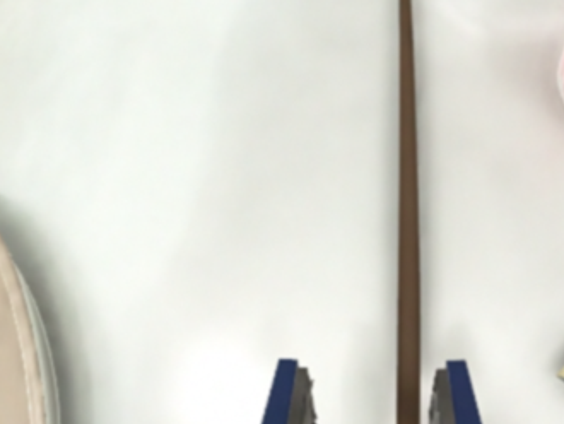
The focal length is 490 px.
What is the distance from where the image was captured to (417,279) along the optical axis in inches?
5.75

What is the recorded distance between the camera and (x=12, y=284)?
16.7 centimetres

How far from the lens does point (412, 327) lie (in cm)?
14.2

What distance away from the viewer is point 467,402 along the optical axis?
7.8 centimetres
